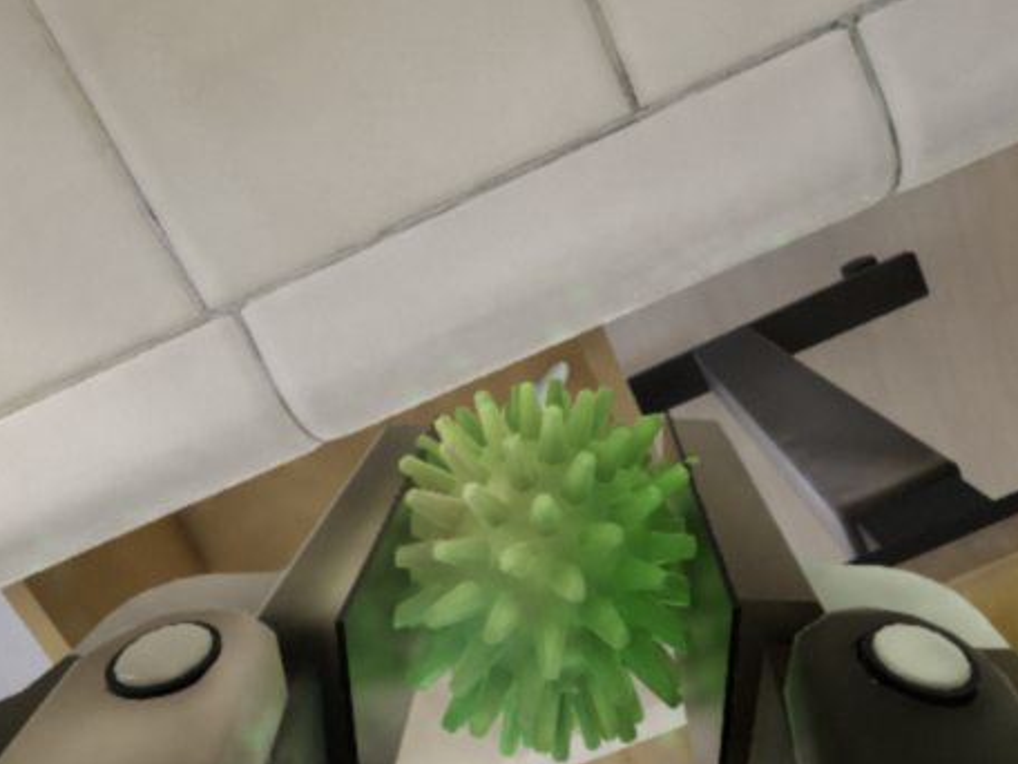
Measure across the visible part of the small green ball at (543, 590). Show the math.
Actual span ≈ 3.5 cm
Opposite edges: (536, 752), (554, 377)
Apparent span = √((554 - 536)² + (752 - 377)²) = 375 px
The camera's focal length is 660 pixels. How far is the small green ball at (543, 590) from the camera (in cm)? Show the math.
Depth = focal length · actual span / apparent span = 660 · 3.5 / 375 = 6.2 cm
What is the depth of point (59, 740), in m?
0.032
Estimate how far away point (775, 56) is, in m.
0.148
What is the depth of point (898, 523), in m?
0.454
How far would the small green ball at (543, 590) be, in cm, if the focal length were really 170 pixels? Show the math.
Depth = focal length · actual span / apparent span = 170 · 3.5 / 375 = 1.6 cm
